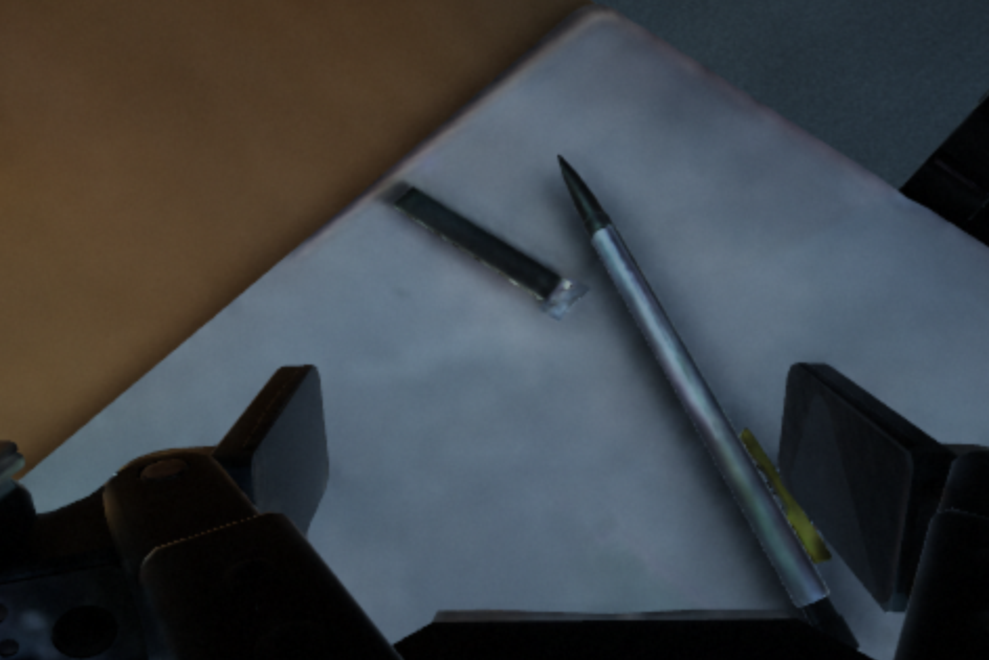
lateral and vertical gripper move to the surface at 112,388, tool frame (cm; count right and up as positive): -12.4, -2.6
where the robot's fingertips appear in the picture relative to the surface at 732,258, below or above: below
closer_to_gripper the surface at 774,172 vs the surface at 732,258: surface at 732,258
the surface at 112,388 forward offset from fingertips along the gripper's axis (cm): 7.3
